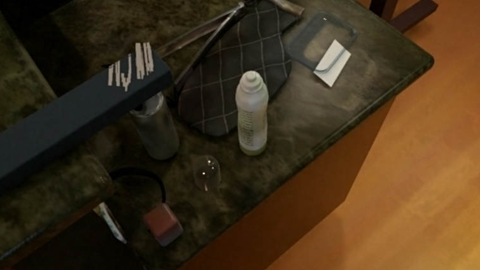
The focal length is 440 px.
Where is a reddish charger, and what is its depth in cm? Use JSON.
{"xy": [159, 216], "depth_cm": 63.9}
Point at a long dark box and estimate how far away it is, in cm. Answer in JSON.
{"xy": [5, 165], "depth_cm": 53.2}
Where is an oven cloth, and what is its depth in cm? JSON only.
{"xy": [200, 93], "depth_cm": 80.8}
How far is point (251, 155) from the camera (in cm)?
74.5
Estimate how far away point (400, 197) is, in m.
1.610
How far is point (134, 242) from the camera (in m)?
0.682
